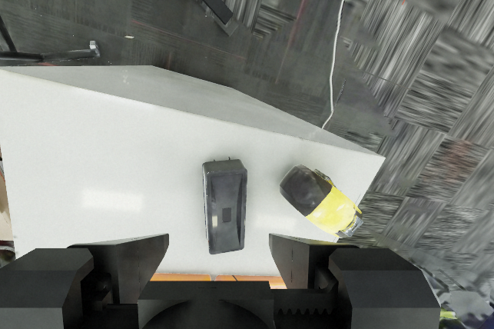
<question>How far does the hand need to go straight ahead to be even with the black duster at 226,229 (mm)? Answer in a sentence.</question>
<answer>To be level with the black duster at 226,229, the gripper must still advance 81 mm.</answer>
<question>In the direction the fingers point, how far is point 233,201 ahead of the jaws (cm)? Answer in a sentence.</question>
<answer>Projected onto the approach axis, the distance from the fingertips to point 233,201 comes to 7.0 cm.</answer>
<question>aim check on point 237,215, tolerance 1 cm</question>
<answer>Nope.</answer>
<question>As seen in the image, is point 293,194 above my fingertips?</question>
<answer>Yep.</answer>
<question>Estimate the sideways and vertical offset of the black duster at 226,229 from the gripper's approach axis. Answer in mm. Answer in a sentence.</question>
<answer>In the gripper's frame, pointing the fingers straight at the black duster at 226,229 calls for a shift of 5 mm right and 28 mm down.</answer>
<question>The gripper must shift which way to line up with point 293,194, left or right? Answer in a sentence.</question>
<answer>Point 293,194 lies to the gripper's right.</answer>
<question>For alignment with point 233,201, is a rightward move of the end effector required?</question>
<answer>Yep.</answer>
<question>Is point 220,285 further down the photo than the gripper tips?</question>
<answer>Yep.</answer>
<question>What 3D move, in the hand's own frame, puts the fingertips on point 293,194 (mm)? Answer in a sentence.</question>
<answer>Measured from the fingertips in the gripper's frame, point 293,194 lies 80 mm right, 24 mm up and 55 mm forward.</answer>
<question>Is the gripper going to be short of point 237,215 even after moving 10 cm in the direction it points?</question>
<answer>Nope.</answer>
